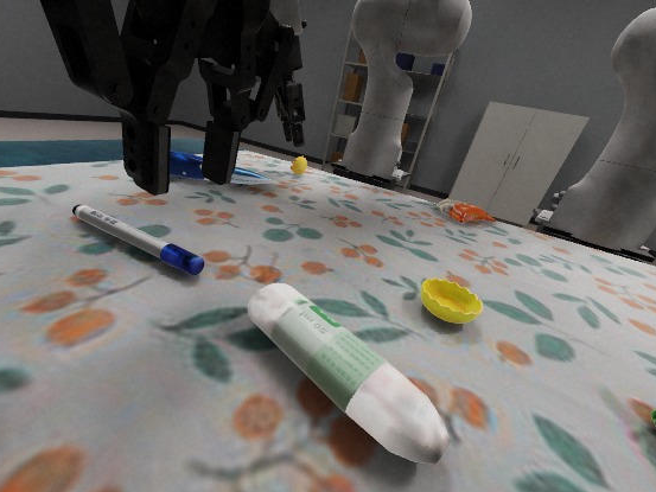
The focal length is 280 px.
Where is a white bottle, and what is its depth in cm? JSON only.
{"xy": [290, 311], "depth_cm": 16.4}
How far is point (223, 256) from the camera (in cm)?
25.8
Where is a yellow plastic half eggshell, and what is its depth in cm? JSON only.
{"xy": [467, 306], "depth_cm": 24.1}
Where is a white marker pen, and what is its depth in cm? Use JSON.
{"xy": [119, 229], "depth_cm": 23.9}
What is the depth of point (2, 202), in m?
0.272
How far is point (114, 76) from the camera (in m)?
0.112
